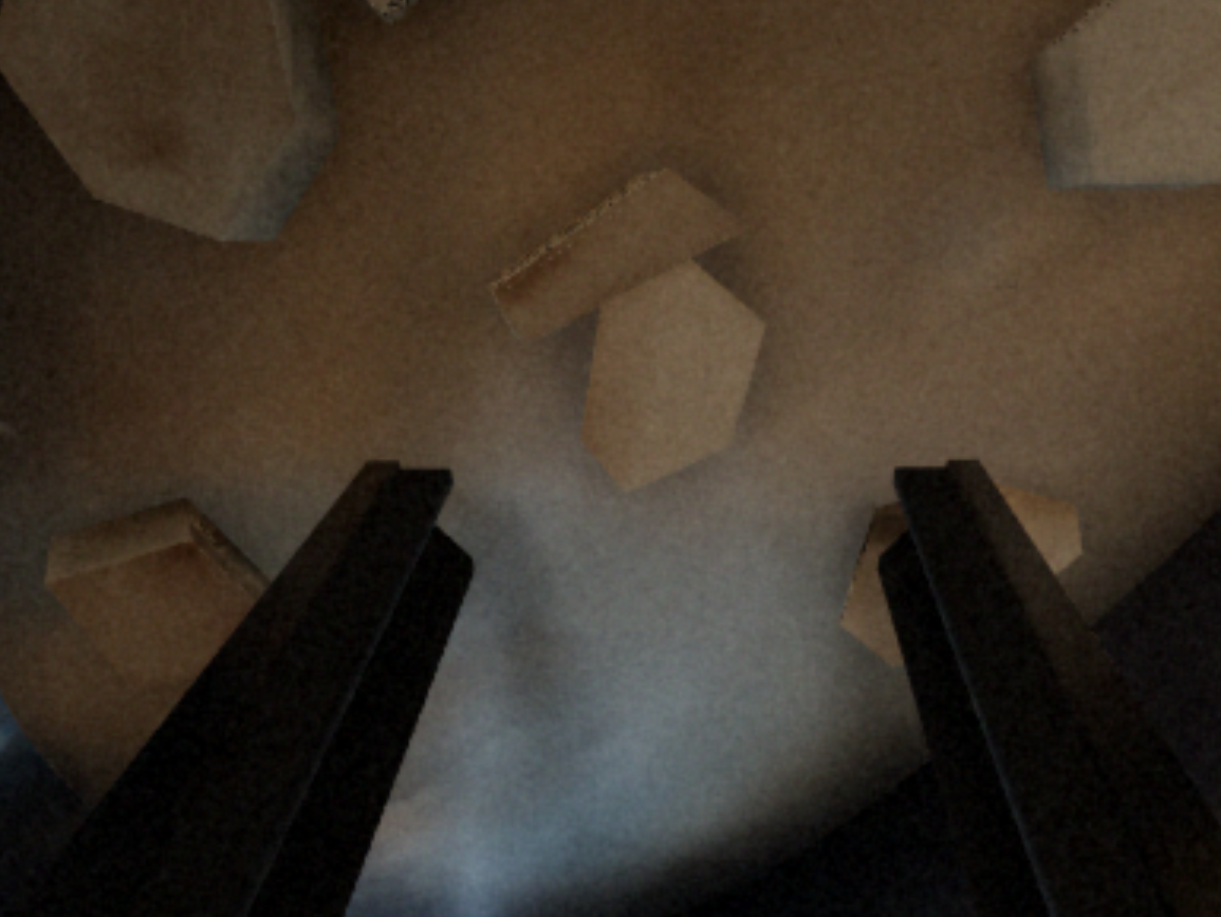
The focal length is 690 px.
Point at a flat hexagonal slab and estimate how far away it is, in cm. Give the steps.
Position in the image: (642, 360)
Opposite edges: (593, 358), (745, 402)
Apparent span = sqrt((745 - 593)^2 + (402 - 358)^2) = 158 px
Physical span ≈ 2.5 cm
Distance = focal length * physical span / apparent span = 690 * 2.5 / 158 = 10.9 cm
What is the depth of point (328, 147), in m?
0.092
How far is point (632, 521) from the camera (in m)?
0.138
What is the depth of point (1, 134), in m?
0.090
